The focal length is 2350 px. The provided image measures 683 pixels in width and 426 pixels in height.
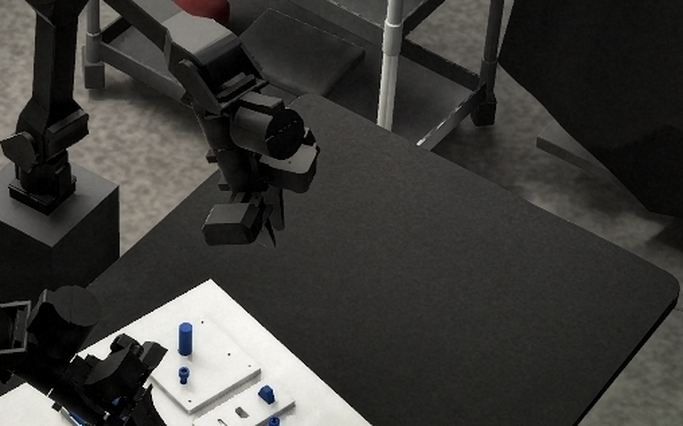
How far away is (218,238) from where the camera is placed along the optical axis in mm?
2619

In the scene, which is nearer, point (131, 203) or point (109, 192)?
point (109, 192)

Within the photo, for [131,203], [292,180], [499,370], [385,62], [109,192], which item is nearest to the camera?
[292,180]

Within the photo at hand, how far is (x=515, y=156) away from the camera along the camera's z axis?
14.335ft

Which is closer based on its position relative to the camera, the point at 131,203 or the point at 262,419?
the point at 262,419

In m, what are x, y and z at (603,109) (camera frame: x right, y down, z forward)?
(0.451, -0.178, 4.039)

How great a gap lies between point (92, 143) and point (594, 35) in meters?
0.98

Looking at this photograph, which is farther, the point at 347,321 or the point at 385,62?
the point at 385,62

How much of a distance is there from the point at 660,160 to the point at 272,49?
2.550 feet

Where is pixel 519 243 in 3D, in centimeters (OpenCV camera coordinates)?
(22.7, 3.9, 299.2)

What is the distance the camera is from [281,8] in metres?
4.49

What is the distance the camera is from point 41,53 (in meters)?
2.80

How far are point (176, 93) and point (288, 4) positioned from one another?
35.2 cm

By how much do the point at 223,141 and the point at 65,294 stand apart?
0.24 meters

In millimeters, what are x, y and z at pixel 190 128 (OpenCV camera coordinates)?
(-282, -158, 4374)

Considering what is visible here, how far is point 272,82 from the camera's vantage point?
4.32 metres

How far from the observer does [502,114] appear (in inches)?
175.26

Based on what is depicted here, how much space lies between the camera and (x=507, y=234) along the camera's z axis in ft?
9.85

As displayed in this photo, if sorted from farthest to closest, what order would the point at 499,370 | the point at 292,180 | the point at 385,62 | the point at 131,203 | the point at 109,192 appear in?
the point at 131,203 → the point at 385,62 → the point at 109,192 → the point at 499,370 → the point at 292,180

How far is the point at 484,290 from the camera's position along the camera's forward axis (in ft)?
9.61

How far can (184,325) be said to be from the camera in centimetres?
278.1

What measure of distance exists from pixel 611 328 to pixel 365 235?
336 mm

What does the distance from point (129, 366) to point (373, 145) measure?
0.66m
